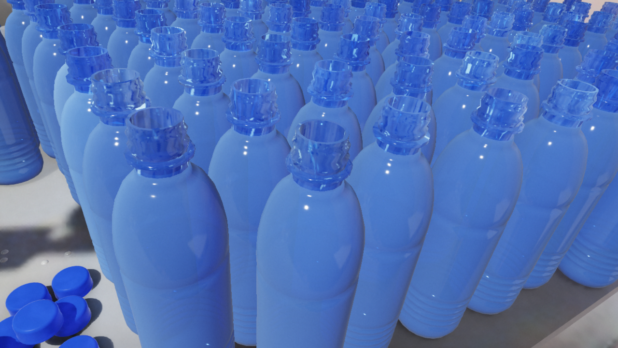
How far would I have to move to get from the point at (71, 268) to the open bottle @ (321, 239) in a straight line? Say it as you would aloud.
Two hundred seventy-two millimetres

What's the depth of the point at (72, 306) in this frame? Say it as you would aloud.
Three hundred three millimetres

Camera-to-point at (61, 309) range? Say it as you would aloud.
Three hundred millimetres

